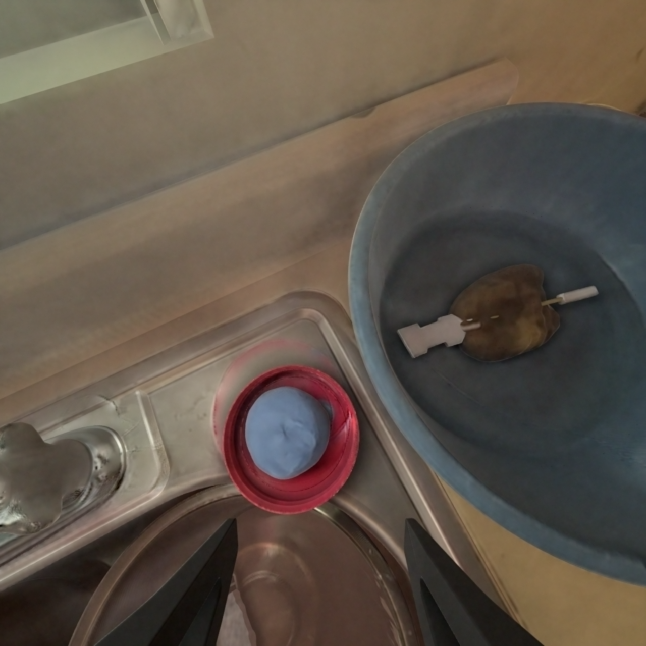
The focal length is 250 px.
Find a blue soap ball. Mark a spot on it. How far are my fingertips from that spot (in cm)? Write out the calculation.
Where the fingertips would meet: pixel (321, 531), depth: about 9.0 cm
Blue soap ball: pixel (277, 421), depth: about 15.4 cm
Forward = object depth - fingertip depth = 15.4 - 9.0 = 6.4 cm
Right of the fingertips: about -2.8 cm
Down from the fingertips: about -1.5 cm
Straight-line distance = sqrt(forward^2 + right^2 + down^2) = sqrt(6.4^2 + (-2.8)^2 + (-1.5)^2) = 7.1 cm
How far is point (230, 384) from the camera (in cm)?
18.9
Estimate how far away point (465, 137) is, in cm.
15.2
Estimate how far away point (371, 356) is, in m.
0.110
